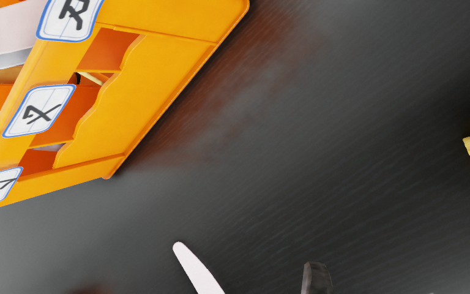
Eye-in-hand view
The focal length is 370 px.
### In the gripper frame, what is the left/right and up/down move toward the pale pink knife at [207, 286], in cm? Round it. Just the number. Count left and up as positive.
(8, -11)

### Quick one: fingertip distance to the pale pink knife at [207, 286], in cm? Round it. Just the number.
20

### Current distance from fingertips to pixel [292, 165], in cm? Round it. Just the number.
14

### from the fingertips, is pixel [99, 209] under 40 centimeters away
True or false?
True.

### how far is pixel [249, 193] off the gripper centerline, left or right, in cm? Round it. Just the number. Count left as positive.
5

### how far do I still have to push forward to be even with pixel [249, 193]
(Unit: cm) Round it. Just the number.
15

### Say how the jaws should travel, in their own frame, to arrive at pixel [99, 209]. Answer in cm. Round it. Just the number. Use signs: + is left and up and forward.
(19, -7, 21)

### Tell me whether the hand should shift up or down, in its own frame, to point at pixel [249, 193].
down

